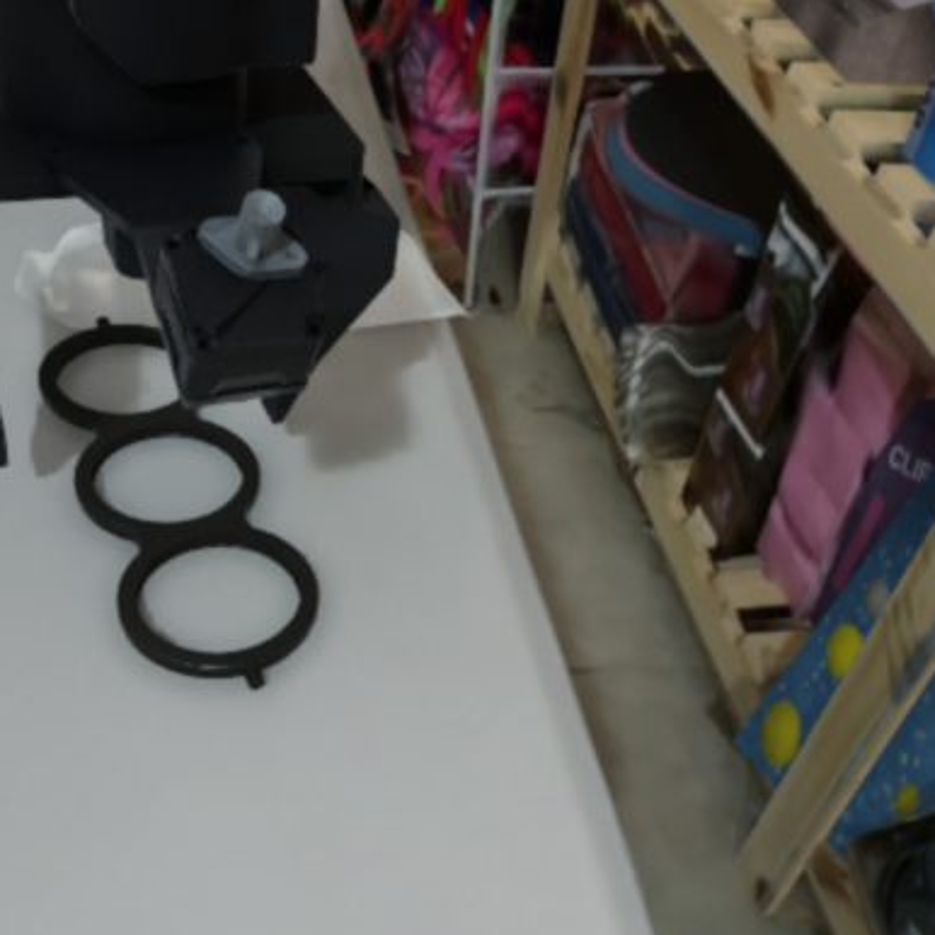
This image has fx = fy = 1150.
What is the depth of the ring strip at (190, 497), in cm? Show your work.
Actual size ≈ 5.0 cm
Edge pixels: (115, 535), (259, 463)
Size in the image = √((259 - 115)² + (535 - 463)²) = 161 px
Depth = focal length × actual size / size in the image = 1150 × 5.0 / 161 = 35.7 cm
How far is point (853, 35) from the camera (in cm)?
89.8
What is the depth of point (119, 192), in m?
0.239
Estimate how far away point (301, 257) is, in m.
0.214
